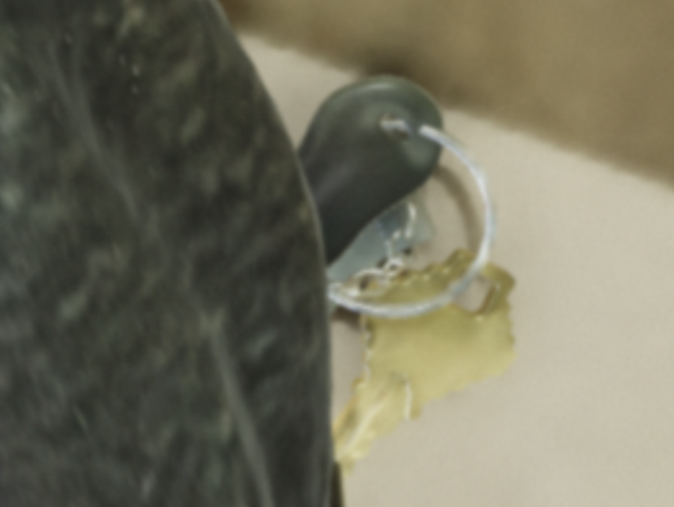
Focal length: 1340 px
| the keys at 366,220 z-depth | 17.8 centimetres |
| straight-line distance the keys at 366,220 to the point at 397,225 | 0.8 centimetres |
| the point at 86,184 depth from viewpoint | 10.9 centimetres |
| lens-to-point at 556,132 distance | 18.8 centimetres |
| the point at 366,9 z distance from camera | 17.7 centimetres |
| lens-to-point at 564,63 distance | 18.4 centimetres |
